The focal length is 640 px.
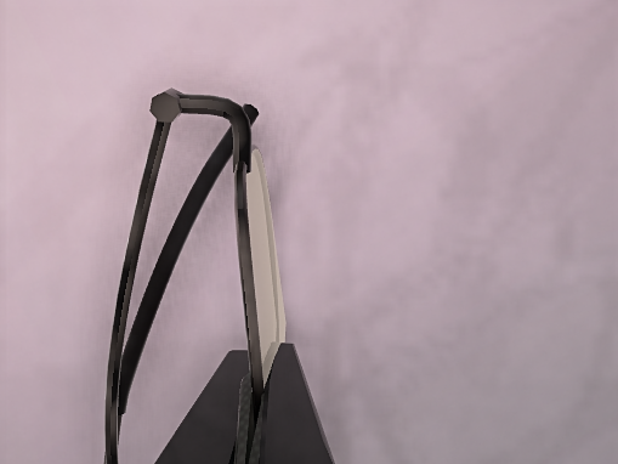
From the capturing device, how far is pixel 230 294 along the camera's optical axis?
111mm

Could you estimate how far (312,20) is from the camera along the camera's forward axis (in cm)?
9.6

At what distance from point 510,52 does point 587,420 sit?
69 millimetres

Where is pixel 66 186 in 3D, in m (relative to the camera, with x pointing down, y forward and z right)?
(-0.007, 0.104, -0.039)

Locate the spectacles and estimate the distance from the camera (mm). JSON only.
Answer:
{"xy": [170, 105], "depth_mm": 70}

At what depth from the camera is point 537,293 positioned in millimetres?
111

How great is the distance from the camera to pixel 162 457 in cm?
6.1

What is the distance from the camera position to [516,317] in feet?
0.368

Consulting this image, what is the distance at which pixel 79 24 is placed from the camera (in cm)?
9.6

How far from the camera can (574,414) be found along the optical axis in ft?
0.390

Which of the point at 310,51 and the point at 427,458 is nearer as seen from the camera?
the point at 310,51

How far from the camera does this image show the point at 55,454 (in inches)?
4.81

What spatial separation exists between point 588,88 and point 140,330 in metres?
0.076

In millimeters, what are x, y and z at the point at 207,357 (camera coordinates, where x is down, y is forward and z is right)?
(22, 115, -18)

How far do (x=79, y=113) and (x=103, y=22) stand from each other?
15 mm

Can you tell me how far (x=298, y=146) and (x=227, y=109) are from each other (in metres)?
0.031

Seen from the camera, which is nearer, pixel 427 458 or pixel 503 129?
pixel 503 129
